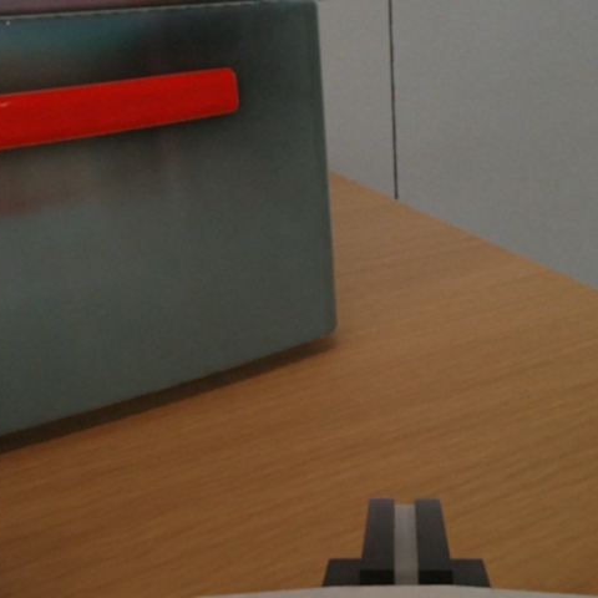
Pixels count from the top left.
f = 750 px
To grab pixel column 238, row 206, do I steer left or right? Answer in JSON.
=> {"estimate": "left"}
To grab pixel column 5, row 457, do I steer left or right? Answer in JSON.
=> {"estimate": "left"}
My fingers vs pixel column 86, row 150: how far apart, left to right? I need it in centimeters. Round it. Answer in JSON. Use signs: + is right.
=> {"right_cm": -14}
